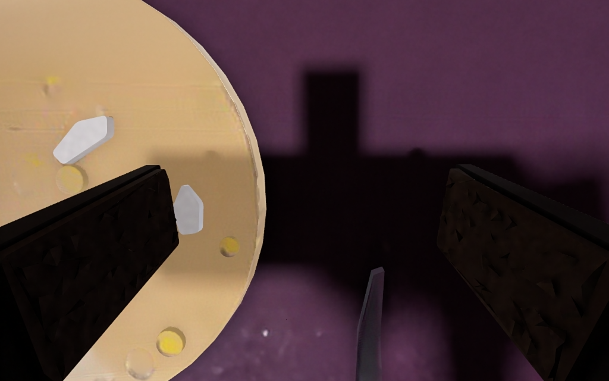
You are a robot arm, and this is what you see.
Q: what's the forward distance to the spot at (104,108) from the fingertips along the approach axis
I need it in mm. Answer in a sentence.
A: In the pointing direction, the distance still to close between the jaws and the spot at (104,108) is 49 mm.
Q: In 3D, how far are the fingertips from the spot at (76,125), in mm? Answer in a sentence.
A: The straight-line distance between the gripper tips and the spot at (76,125) is 111 mm.
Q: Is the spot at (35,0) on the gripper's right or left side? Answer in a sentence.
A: Measured against the claw, the spot at (35,0) lies left.
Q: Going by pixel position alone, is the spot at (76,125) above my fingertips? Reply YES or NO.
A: YES.
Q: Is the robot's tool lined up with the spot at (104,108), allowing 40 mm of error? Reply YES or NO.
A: NO
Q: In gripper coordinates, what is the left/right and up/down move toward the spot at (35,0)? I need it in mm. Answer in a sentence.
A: To line the gripper up with the spot at (35,0) in its own frame, it should move 119 mm to the left and 69 mm up.
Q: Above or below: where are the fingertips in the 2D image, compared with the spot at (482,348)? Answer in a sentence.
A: The fingertips appear above the spot at (482,348) in the 2D image.
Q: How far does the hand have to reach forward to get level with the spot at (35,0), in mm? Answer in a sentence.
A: Measured along the approach axis, the fingertips are short of the spot at (35,0) by 63 mm.
